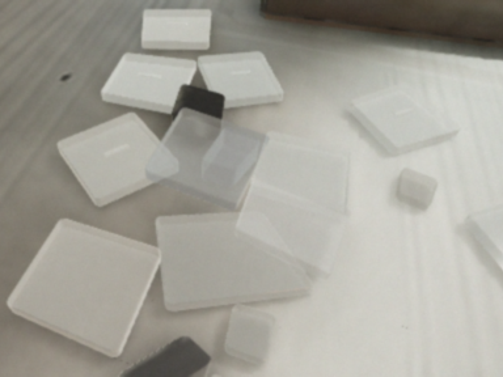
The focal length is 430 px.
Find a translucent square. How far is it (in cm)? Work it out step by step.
Pixel: (94, 284)
Endpoints: (61, 333), (106, 231)
Size in pixels = √((106 − 61)² + (333 − 231)²) = 111 px
Real size ≈ 3.3 cm
Distance from the camera = focal length × real size / size in pixels = 430 × 3.3 / 111 = 12.8 cm
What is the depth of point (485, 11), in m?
0.221
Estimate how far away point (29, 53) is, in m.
0.203
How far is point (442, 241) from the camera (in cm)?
14.7
